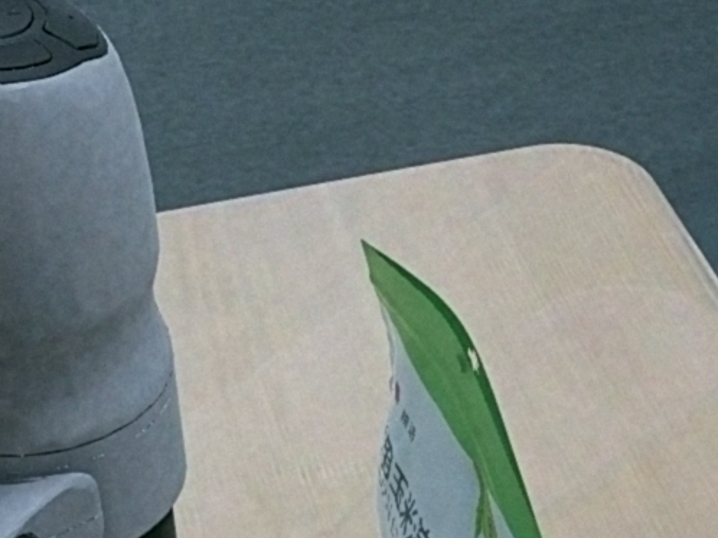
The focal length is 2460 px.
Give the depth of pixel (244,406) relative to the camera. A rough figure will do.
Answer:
1.16m
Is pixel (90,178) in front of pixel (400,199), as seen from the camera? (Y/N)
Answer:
Y
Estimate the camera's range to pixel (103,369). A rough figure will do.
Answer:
0.75m
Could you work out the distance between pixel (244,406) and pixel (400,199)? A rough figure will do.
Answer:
0.19m
